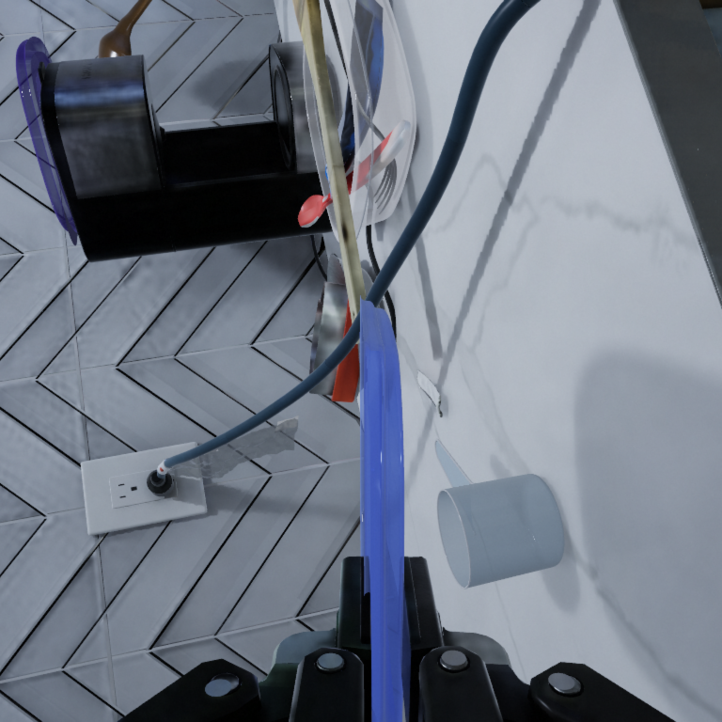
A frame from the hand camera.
Operator: Along the gripper's pointing direction, how far is the fingertip plane from the power cable @ column 505, row 15 (inches)?
Robot: approx. 4.9 in
Operator: What is the two-direction offset between the gripper axis and the power cable @ column 505, row 15 (inches)?
Robot: right 1.8 in; up 5.8 in
Operator: how far left right up down to get on the wooden utensil @ column 306, row 21
[inches]
Robot: left 1.5 in; up 7.5 in
Operator: I'd like the distance from the camera to the frosted measuring scoop @ column 515, row 507. [inches]
Robot: approx. 13.7 in
Operator: Is the frosted measuring scoop @ column 515, row 507 on the gripper's right or left side?
Robot: right
Operator: If we only count the gripper's forward direction, how far is the wooden utensil @ column 306, row 21 from the fingertips (inches)?
Robot: approx. 14.9 in
